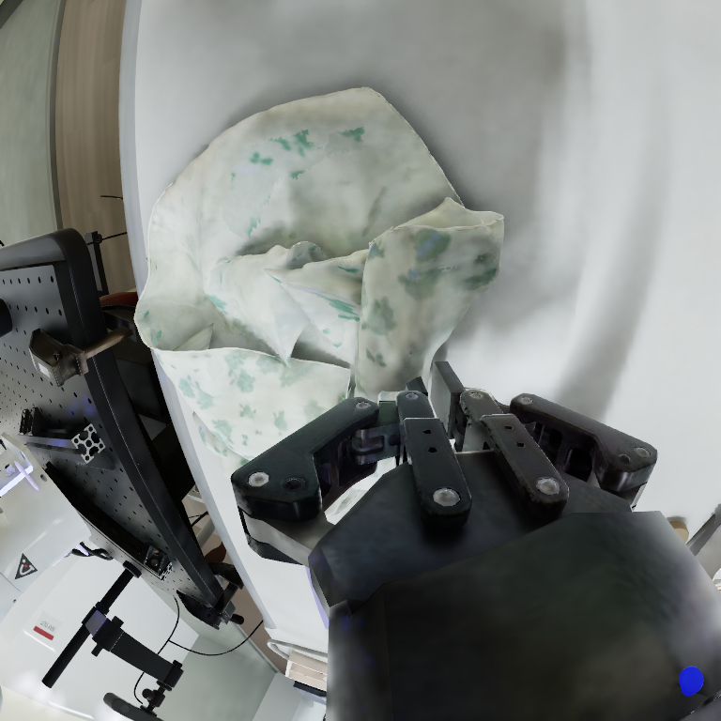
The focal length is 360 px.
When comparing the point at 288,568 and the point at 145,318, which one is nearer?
the point at 145,318

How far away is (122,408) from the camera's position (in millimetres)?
303

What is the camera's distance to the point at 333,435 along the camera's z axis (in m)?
0.10

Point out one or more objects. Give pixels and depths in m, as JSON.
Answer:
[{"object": "patterned cloth", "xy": [338, 278], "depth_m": 0.155}]

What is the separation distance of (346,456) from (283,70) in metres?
0.18

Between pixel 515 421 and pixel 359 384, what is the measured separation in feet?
0.23

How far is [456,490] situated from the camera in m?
0.07

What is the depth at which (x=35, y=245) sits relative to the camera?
0.23m

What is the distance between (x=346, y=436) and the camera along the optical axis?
0.11 m

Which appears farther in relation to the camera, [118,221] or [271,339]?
[118,221]

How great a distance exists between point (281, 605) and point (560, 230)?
55.1 centimetres

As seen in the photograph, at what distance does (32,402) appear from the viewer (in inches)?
13.69

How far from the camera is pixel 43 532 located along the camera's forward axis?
0.28 metres

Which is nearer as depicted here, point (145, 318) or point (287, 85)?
point (287, 85)

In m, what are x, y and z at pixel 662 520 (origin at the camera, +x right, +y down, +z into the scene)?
(0.050, 0.027, 0.040)

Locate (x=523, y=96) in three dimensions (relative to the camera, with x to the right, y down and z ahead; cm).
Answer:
(6.8, -11.1, 11.0)

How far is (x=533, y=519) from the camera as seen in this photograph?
7.0cm

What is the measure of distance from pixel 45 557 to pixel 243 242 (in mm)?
461
